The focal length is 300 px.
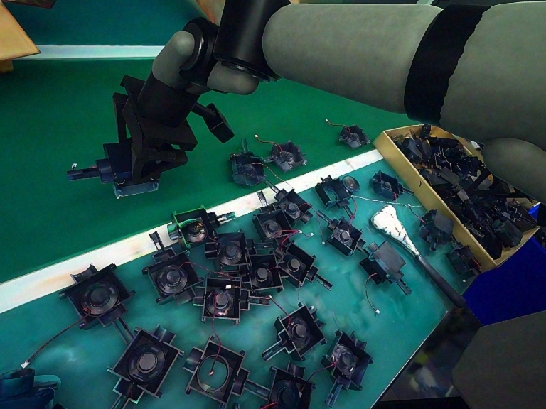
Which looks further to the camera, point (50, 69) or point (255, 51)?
point (50, 69)

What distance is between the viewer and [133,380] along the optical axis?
0.369m

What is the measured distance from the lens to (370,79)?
180 millimetres

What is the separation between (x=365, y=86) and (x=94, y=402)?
439 mm

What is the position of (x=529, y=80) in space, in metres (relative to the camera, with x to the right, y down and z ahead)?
(0.110, -0.053, 0.128)

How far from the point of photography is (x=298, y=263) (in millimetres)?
534

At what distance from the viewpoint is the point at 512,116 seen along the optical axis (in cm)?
13.7

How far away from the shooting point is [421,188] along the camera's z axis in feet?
2.629

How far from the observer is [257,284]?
495 millimetres

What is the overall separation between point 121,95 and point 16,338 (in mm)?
320

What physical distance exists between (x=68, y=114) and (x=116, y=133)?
87mm

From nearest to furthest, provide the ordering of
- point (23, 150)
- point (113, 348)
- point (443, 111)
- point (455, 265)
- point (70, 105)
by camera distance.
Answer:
point (443, 111) → point (113, 348) → point (23, 150) → point (70, 105) → point (455, 265)

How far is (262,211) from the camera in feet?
1.896

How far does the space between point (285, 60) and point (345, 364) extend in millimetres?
445

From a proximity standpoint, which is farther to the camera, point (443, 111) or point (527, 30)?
point (443, 111)

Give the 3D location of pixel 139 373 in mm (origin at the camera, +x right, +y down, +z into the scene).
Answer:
(-166, 211, 371)

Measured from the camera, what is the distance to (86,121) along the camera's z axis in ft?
1.845
